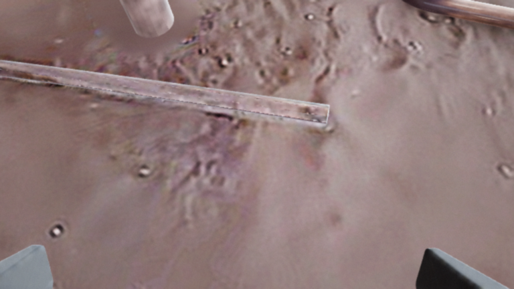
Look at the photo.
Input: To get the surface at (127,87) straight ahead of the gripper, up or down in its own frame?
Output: To aim directly at the surface at (127,87), the end effector must shift, in its own frame, down.
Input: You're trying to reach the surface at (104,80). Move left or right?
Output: Should be left.
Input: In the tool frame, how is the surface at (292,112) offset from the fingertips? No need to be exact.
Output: Shift 5 cm right, 9 cm down and 32 cm forward.
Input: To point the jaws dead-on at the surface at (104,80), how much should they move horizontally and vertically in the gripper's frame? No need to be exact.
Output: To line the gripper up with the surface at (104,80) in its own frame, it should move 16 cm left and 7 cm down.
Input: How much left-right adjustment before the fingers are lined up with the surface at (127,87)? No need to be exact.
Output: It's 13 cm left.
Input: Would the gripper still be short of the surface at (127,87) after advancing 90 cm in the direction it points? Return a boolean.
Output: false
